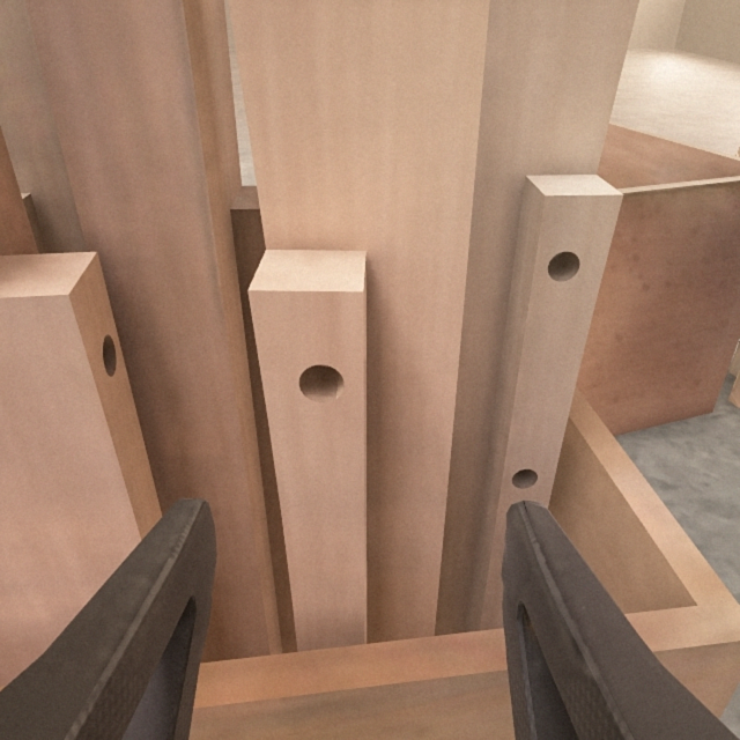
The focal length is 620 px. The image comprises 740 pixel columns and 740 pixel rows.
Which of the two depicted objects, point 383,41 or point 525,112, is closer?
point 383,41

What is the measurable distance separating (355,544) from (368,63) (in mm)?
104

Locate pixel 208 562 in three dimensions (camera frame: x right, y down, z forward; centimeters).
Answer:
(-2.6, 3.2, 10.1)

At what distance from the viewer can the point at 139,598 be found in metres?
0.076

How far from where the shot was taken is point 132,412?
0.147 meters

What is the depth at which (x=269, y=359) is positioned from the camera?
0.121 metres

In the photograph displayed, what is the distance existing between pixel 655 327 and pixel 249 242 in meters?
0.462

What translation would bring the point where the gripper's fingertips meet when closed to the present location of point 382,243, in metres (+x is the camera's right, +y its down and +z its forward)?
(0.004, -0.052, 0.025)

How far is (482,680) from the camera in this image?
0.149m

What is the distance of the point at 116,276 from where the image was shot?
139 mm

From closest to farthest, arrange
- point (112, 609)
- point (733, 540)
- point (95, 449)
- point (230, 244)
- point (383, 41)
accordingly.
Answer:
point (112, 609), point (383, 41), point (95, 449), point (230, 244), point (733, 540)

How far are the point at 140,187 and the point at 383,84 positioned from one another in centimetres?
5.5

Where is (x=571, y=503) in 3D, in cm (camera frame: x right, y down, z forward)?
(7.8, 5.1, 23.8)

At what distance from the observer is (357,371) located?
122mm

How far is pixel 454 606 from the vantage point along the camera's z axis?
0.285m

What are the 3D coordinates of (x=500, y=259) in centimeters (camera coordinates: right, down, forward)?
(4.1, -3.5, 19.5)

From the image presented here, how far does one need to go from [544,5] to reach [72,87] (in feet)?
0.382

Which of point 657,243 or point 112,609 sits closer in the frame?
point 112,609

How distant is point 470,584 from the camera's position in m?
0.277

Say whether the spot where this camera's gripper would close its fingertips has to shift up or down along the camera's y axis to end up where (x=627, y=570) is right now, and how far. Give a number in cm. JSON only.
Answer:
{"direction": "down", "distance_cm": 3.9}

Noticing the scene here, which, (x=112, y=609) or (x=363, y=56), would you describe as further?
(x=363, y=56)

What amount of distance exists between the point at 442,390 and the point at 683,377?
0.509 m

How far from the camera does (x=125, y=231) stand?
134 millimetres

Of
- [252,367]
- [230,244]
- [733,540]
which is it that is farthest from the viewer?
[733,540]

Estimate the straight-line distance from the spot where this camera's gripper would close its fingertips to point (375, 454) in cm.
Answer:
5.6

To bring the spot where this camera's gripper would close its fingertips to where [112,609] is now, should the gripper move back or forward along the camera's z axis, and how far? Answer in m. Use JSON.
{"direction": "back", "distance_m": 0.030}

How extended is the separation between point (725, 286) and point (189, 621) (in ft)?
1.844
